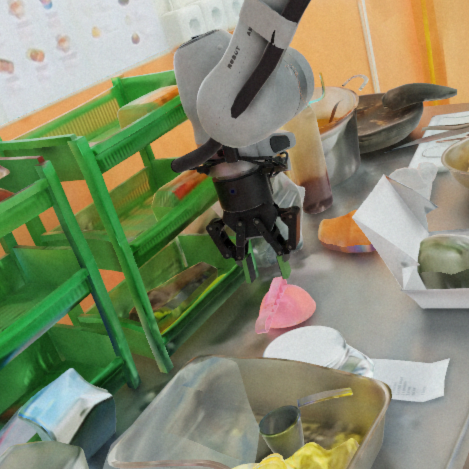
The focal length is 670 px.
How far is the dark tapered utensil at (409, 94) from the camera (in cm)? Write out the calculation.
Real span: about 16.2 cm
Edges: (382, 101), (446, 86)
Span in pixels = sqrt((446 - 382)^2 + (101 - 86)^2) = 66 px
Depth = focal length * real span / span in pixels = 670 * 16.2 / 66 = 164.5 cm
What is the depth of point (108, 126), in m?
1.121
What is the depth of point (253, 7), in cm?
70.1
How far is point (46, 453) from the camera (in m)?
0.793
